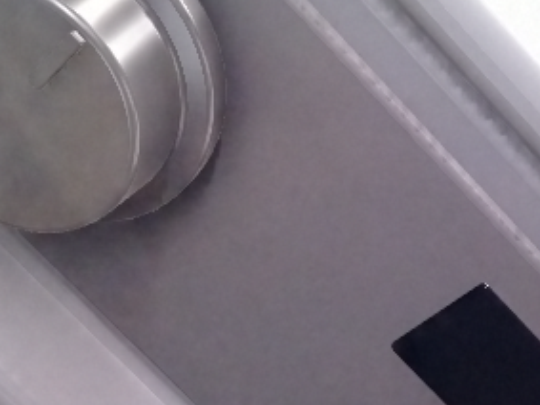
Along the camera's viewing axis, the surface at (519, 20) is 142 millimetres out.
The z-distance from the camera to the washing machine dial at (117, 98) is 139 millimetres.
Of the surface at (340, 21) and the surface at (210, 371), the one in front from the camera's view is the surface at (340, 21).
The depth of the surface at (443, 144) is 149 millimetres.
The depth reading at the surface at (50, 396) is 181 millimetres.
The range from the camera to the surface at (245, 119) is 155 millimetres.
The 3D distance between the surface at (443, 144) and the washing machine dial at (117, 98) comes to 46 millimetres.
